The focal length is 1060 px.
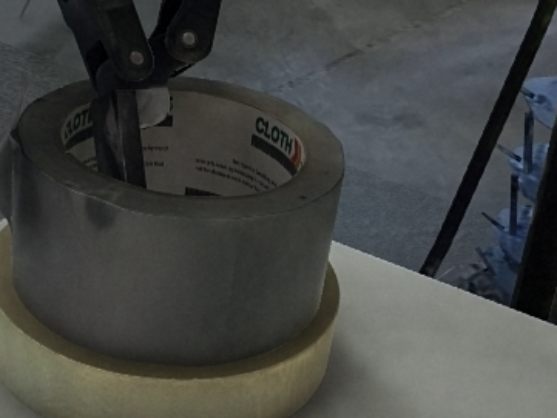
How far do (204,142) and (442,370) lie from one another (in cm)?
11.3

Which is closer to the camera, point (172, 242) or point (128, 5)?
point (172, 242)

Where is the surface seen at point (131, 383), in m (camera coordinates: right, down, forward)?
(-0.041, 0.049, 0.305)

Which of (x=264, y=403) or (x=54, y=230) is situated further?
(x=264, y=403)

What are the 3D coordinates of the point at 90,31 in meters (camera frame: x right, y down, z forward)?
(-0.058, -0.054, 0.321)

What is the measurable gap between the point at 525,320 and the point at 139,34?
0.187m

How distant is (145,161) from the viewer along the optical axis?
1.226 feet

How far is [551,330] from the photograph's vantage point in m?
0.402

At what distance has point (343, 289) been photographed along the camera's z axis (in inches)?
15.99

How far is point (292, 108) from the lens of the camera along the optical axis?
1.187 feet

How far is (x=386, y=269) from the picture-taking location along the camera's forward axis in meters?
0.424

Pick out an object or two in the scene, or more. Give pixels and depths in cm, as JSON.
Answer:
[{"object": "beige masking tape", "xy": [283, 387], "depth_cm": 32.6}, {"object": "gray tape", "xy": [172, 267], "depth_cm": 29.3}]

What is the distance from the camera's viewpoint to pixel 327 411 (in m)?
0.343

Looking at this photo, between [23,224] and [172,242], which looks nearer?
[172,242]

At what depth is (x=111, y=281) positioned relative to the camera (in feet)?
0.976

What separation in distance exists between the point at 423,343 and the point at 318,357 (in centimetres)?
5.9

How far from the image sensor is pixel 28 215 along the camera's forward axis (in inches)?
12.17
